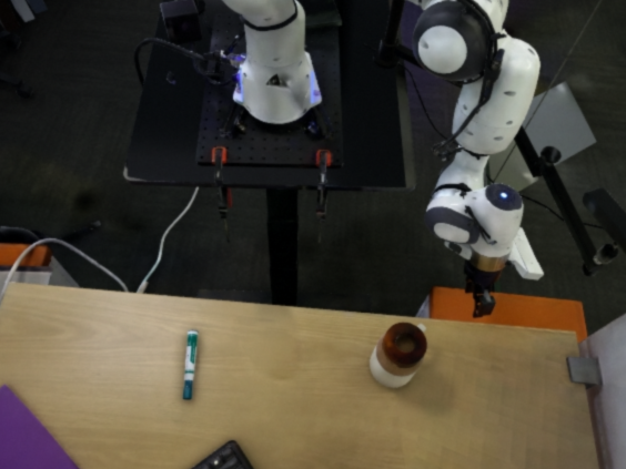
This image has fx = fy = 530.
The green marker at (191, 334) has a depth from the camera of 40.3 inches.
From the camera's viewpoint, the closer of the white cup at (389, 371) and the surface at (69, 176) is the white cup at (389, 371).
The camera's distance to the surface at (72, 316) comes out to 41.5 inches.
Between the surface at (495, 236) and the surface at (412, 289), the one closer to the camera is the surface at (495, 236).
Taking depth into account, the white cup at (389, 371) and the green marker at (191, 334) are 15.2 inches apart.
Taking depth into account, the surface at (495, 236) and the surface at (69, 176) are 69.9 inches apart.
